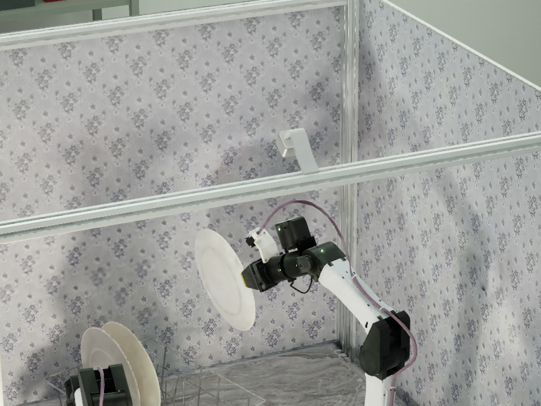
[request] what depth is the plate seen at <225, 297> at
Tell me briefly.
[reply] Roughly 4.34m from the viewpoint.
[request] what depth is point <297, 87> at
Tell me briefly.
[reply] Roughly 4.58m from the viewpoint.
[request] what depth is point <129, 352> at
Tell me briefly.
[reply] Roughly 4.39m from the viewpoint.
